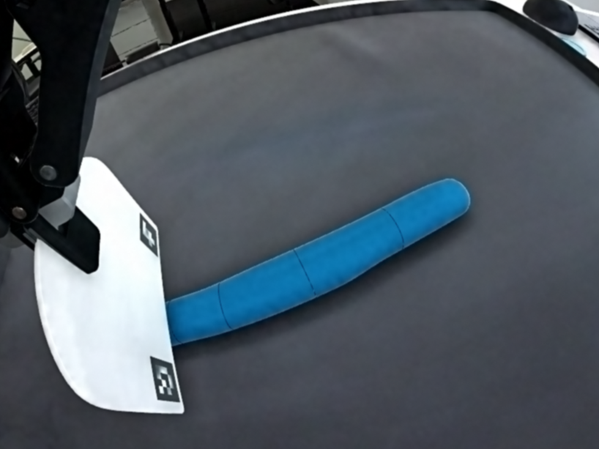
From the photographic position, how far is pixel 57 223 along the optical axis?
7.7cm

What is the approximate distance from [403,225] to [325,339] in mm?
77

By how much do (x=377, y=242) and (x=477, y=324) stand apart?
0.08 m

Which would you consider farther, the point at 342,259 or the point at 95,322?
the point at 342,259

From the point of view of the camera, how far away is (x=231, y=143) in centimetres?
26.1

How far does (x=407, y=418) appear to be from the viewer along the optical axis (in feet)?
0.42

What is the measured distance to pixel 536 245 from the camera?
16.3cm

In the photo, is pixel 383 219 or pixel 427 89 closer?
pixel 383 219

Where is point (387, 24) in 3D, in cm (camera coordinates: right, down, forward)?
(13.1, -28.9, 36.6)

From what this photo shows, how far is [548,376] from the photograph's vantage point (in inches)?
4.68

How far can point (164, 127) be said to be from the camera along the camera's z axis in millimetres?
298

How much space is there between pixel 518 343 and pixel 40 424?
333 millimetres

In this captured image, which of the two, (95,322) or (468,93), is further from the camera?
(468,93)

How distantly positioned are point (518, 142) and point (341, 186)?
0.17 meters

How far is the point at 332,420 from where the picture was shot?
0.14m

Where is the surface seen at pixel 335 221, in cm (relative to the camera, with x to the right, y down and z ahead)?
(2.4, -0.2, 20.0)

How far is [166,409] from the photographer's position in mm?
110
